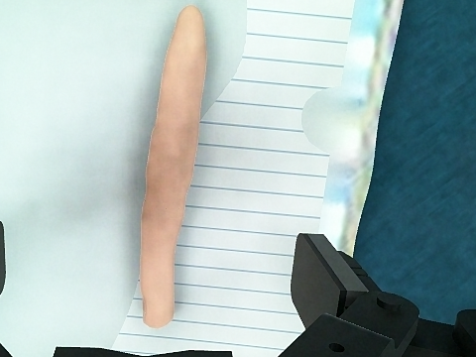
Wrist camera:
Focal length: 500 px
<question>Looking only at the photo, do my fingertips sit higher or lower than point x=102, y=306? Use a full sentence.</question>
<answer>In the photo, the fingertips appear higher than point x=102, y=306.</answer>
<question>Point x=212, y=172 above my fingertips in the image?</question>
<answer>Yes.</answer>
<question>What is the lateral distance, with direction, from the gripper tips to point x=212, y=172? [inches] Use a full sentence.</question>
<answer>The off-center distance of point x=212, y=172 from the gripper centerline is 0.8 in right.</answer>
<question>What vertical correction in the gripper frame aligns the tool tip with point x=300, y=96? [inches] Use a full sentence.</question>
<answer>In the gripper frame, the vertical correction needed to align with point x=300, y=96 is 1.7 in up.</answer>
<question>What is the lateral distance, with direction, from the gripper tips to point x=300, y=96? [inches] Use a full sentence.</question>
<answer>The off-center distance of point x=300, y=96 from the gripper centerline is 2.0 in right.</answer>
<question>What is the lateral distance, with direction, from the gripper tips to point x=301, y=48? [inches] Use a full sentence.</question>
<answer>The off-center distance of point x=301, y=48 from the gripper centerline is 2.0 in right.</answer>
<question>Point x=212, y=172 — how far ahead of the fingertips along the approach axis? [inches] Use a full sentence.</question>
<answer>The gripper's remaining advance to be level with point x=212, y=172 is 1.1 in.</answer>
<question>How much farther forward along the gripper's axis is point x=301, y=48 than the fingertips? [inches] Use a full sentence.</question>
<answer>The fingertips would draw even with point x=301, y=48 after a forward move of 1.1 in.</answer>
